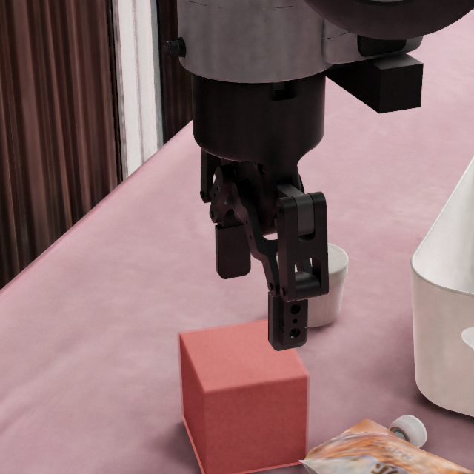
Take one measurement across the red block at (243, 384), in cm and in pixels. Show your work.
Actual size ≈ 9.8 cm
Opposite edges: (235, 323), (256, 471)
Apparent size = √((256 - 235)² + (471 - 323)²) = 149 px
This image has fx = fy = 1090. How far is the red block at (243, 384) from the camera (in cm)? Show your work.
Depth = focal length · actual size / apparent size = 1090 · 9.8 / 149 = 71.7 cm
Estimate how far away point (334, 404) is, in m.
0.77
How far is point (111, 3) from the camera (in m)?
1.23
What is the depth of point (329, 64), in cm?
58.1
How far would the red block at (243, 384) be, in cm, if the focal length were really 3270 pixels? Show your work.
Depth = focal length · actual size / apparent size = 3270 · 9.8 / 149 = 215.1 cm
